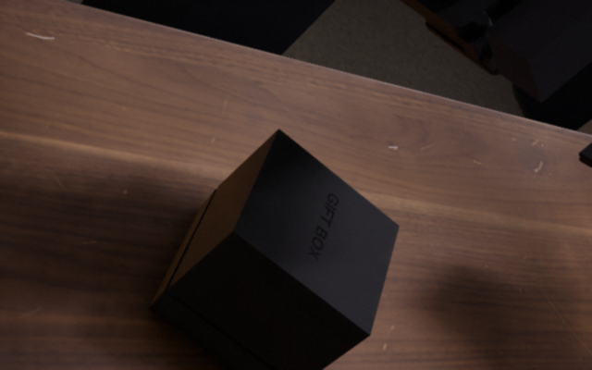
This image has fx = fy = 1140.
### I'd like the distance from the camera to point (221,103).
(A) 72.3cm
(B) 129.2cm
(A)

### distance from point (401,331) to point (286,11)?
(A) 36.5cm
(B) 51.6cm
(B)

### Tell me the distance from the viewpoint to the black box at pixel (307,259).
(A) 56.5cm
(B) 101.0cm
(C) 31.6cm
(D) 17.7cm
(A)

